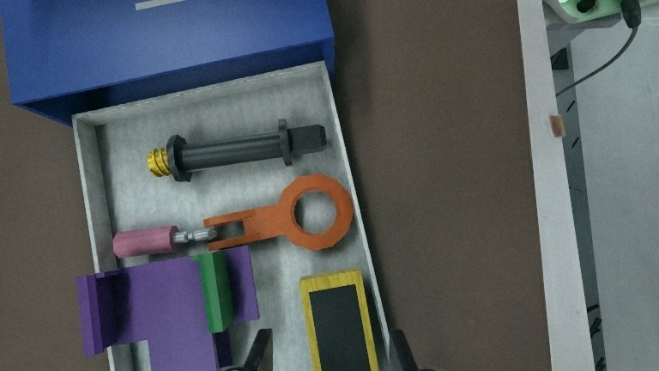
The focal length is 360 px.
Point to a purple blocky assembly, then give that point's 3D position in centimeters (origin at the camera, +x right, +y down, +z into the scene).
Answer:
(201, 304), at (-8.0, 7.4, 22.7)

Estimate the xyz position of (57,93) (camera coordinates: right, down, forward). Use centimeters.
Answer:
(-15.8, -5.4, 21.2)

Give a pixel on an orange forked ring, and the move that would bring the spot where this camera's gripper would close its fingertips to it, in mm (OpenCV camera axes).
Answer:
(261, 228), offset (-47, -46, 77)

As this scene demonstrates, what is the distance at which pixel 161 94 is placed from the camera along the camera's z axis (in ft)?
0.92

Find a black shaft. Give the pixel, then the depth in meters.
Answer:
(234, 148), 0.248 meters

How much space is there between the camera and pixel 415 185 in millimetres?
276

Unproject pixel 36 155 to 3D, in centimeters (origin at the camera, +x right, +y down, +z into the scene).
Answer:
(-22.6, -2.3, 28.0)

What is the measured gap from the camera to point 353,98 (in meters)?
0.28

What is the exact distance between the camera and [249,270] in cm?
22.9

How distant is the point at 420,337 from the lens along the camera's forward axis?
26.3 cm

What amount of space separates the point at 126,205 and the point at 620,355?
46.28 inches

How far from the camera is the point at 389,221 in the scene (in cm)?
27.3

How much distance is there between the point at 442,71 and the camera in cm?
28.6

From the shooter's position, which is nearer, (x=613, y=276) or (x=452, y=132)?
(x=452, y=132)

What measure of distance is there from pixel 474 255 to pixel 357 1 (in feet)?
0.72

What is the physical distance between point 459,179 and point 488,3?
0.14 metres

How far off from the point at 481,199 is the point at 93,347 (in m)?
0.27

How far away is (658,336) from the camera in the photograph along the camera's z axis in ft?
2.66

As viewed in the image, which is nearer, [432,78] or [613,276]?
[432,78]

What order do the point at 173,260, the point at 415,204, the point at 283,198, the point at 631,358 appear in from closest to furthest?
the point at 173,260, the point at 283,198, the point at 415,204, the point at 631,358

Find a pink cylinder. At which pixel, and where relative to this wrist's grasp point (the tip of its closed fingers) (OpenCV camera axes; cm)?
[144, 246], offset (-12.6, -3.4, 7.5)
